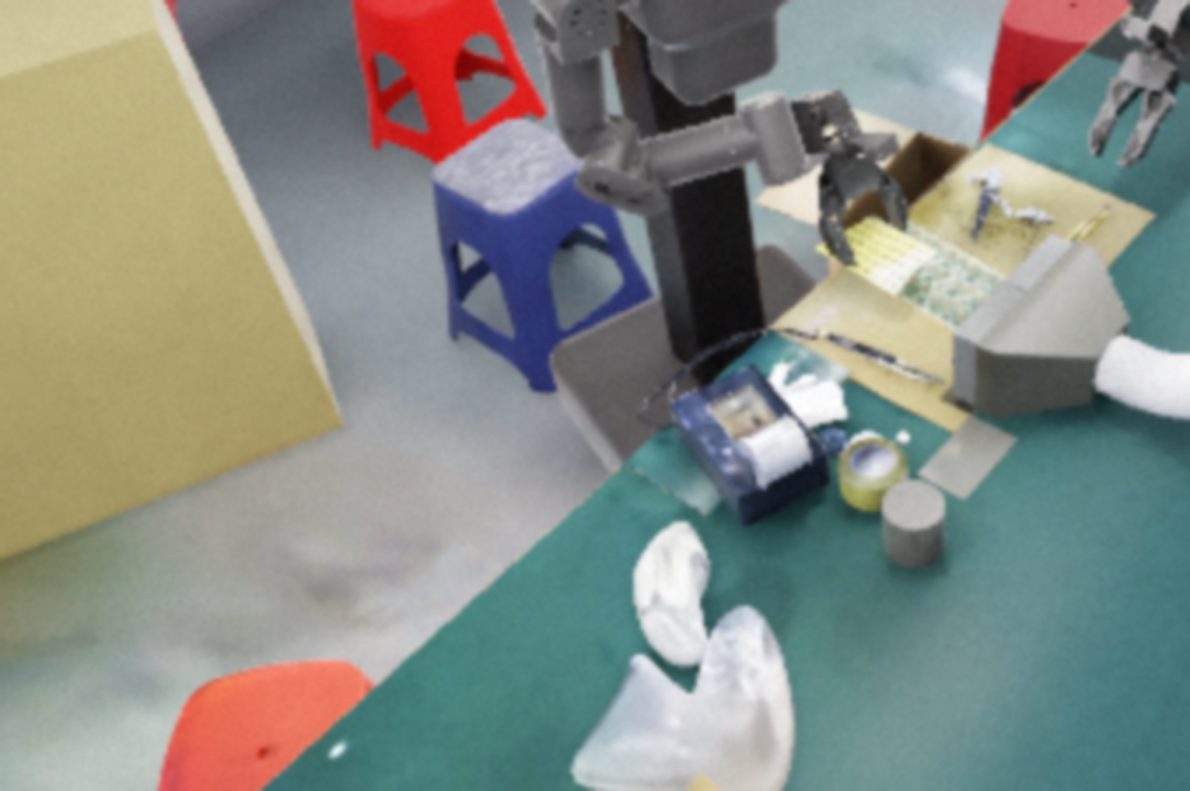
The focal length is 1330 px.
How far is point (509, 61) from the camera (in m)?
3.709
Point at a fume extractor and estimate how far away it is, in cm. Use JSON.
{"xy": [1002, 351], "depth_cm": 174.7}
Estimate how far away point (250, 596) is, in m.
2.724
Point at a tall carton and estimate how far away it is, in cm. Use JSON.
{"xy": [8, 362], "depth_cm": 261.1}
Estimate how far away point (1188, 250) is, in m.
2.030
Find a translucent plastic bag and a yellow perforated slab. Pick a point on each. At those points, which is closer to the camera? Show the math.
Translucent plastic bag: pixel (743, 729), depth ~ 153.6 cm
Yellow perforated slab: pixel (880, 257), depth ~ 200.7 cm
Compare the depths: 153.6 < 200.7
Closer: translucent plastic bag
